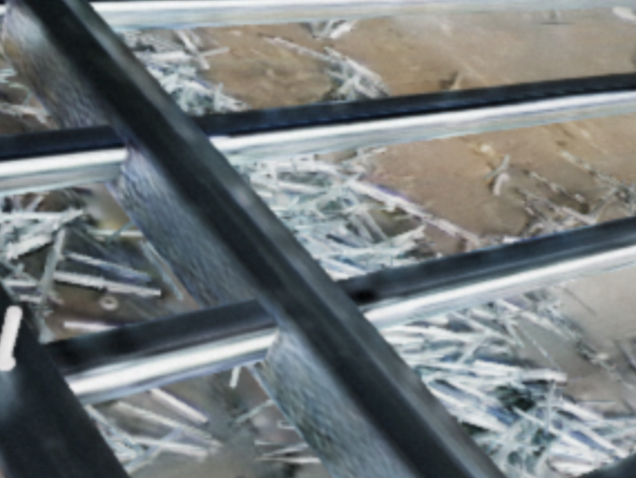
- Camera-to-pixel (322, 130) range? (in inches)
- 25.6 inches.
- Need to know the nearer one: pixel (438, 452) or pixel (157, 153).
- Pixel (438, 452).
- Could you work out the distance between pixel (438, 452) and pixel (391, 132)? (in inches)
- 10.3 inches.
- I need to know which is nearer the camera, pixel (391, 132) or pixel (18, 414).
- Pixel (18, 414).
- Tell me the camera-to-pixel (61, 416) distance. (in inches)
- 16.4 inches.
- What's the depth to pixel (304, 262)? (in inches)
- 21.0 inches.
